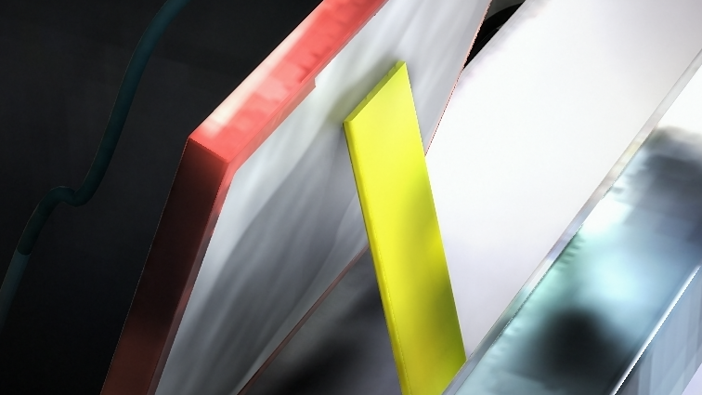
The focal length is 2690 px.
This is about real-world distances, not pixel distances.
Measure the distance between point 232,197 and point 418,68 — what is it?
125 mm

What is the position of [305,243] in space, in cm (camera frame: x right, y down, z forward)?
(-1.1, 1.1, 65.7)

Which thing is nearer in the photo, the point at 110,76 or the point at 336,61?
the point at 336,61

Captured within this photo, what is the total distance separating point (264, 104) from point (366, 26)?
4.5 cm

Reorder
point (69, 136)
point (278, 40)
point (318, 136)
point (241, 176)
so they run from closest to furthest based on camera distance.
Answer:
point (241, 176) < point (318, 136) < point (278, 40) < point (69, 136)

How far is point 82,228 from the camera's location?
1460 mm

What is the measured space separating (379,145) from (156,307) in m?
0.088

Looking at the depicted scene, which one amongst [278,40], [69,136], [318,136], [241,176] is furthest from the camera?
[69,136]

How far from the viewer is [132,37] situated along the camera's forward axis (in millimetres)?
1373

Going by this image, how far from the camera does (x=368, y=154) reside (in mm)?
625

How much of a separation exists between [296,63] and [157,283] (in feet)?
0.178

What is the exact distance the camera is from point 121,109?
1322mm

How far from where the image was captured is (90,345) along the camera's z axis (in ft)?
4.934

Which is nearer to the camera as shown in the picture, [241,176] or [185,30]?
[241,176]

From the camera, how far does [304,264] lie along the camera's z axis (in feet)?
2.198

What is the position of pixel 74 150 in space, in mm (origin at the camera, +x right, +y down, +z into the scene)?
(-147, -25, 1432)

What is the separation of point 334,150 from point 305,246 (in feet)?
0.132

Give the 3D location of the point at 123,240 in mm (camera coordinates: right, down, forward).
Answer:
(-123, 23, 1450)

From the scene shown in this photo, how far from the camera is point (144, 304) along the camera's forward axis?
565 millimetres

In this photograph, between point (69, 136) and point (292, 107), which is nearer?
point (292, 107)

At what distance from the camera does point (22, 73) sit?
1421 millimetres

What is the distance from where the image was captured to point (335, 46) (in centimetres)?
57.0

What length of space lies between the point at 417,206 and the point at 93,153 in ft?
2.605
